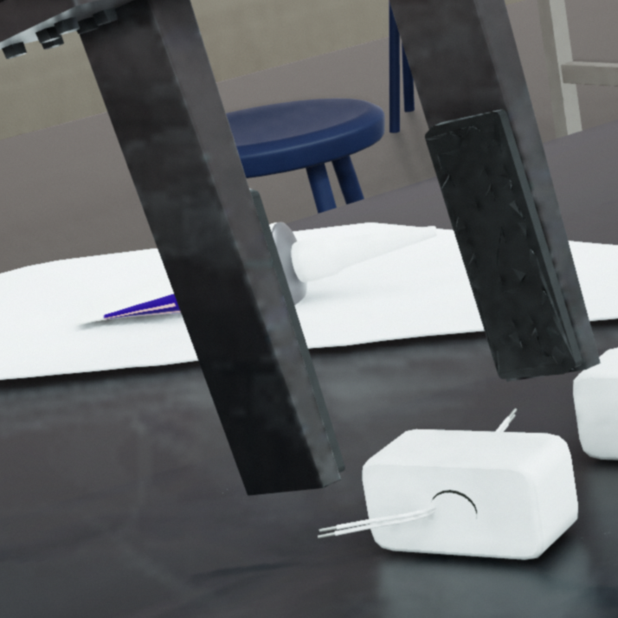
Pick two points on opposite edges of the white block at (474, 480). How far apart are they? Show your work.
Physical size ≈ 4.2 cm
Edge pixels: (362, 473), (575, 488)
Size in the image = √((575 − 362)² + (488 − 473)²) = 214 px
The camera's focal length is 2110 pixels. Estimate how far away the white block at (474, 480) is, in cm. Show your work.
Depth = focal length × physical size ÷ size in the image = 2110 × 4.2 ÷ 214 = 41.4 cm
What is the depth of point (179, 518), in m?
0.467
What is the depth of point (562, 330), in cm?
40.2
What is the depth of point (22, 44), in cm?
36.9
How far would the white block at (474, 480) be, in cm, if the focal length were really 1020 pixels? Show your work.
Depth = focal length × physical size ÷ size in the image = 1020 × 4.2 ÷ 214 = 20.0 cm
